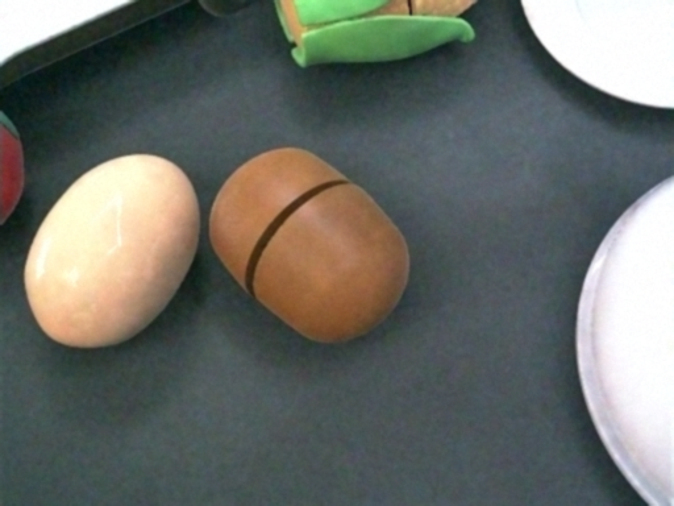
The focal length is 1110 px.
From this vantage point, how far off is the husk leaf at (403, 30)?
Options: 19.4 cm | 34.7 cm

34.7 cm

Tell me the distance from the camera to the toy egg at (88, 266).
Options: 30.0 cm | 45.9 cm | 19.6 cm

30.0 cm

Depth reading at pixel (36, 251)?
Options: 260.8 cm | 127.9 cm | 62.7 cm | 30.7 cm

30.7 cm

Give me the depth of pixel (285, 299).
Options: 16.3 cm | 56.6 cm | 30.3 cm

30.3 cm

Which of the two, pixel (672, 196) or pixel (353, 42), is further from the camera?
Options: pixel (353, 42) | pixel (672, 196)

pixel (353, 42)

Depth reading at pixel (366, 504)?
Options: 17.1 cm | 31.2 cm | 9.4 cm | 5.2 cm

31.2 cm

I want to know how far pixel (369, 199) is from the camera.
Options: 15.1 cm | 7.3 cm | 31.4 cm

31.4 cm

